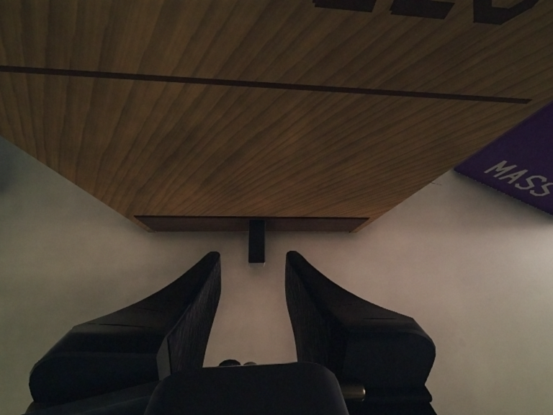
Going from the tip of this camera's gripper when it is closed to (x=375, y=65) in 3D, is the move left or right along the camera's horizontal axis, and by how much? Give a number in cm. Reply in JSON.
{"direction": "right", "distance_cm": 3.3}

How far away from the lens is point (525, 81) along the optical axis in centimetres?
5.4

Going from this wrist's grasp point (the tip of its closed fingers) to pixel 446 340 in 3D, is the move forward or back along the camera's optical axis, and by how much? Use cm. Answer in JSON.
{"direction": "forward", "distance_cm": 3.4}

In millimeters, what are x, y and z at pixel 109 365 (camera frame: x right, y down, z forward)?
(-31, 29, 41)

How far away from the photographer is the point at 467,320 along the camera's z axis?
0.158 meters

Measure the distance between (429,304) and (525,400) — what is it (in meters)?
0.075

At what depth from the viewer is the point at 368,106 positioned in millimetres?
60

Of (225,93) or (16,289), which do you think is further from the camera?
(16,289)

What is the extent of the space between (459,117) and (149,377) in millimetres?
99

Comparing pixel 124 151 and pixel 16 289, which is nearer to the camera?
pixel 124 151

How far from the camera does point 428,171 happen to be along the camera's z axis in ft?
0.300

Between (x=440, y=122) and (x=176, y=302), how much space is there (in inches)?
3.65

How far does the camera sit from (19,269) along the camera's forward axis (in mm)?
145

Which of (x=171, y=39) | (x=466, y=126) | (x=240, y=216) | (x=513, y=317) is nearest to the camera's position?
(x=171, y=39)

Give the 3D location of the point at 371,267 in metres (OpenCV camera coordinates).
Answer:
(0.070, 0.044, 0.166)

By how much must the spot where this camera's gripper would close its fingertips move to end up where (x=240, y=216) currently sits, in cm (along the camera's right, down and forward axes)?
(-1.0, -2.5, 1.8)

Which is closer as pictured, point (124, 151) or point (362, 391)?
point (362, 391)

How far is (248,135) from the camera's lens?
0.227 ft

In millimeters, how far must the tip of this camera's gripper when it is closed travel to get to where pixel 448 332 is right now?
144

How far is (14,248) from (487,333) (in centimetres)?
32.5

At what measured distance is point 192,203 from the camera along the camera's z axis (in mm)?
116

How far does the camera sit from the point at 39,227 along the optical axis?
156 mm

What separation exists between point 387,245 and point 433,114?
131 mm

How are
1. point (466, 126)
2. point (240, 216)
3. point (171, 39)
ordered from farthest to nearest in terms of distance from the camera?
point (240, 216) → point (466, 126) → point (171, 39)

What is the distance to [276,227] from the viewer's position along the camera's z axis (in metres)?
0.153

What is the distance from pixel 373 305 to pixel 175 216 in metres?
0.113

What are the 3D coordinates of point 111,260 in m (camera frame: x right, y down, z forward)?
(-0.111, 0.036, 0.152)
